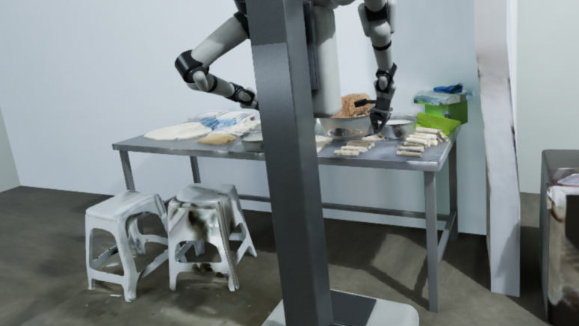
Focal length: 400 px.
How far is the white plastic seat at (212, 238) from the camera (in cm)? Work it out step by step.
Real size ~ 41.6 cm
Endpoints: (212, 184), (212, 272)
Size in the image = 272 - 184 = 88 px
Depth = focal length * real size / size in the image = 400 * 41.6 / 88 = 189.1 cm
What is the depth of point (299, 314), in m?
1.053
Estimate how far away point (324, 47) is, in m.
1.000
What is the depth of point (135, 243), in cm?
220.4
